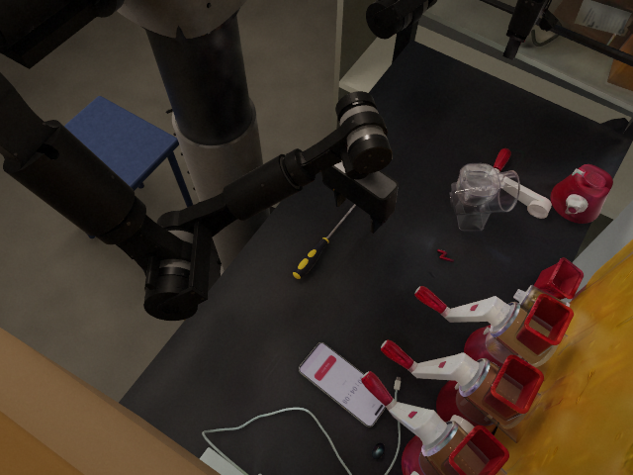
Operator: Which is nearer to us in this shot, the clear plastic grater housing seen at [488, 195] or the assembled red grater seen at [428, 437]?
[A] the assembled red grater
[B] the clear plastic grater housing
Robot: [A]
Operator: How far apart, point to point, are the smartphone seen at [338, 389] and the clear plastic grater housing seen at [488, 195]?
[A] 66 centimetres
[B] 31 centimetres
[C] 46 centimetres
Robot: [C]
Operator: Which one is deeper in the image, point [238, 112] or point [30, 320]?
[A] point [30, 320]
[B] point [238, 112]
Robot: [A]
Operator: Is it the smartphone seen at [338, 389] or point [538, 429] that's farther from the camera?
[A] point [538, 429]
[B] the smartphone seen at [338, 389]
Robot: [B]
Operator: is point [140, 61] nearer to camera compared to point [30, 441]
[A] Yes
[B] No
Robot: [B]
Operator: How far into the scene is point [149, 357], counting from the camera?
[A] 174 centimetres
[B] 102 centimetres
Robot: [A]
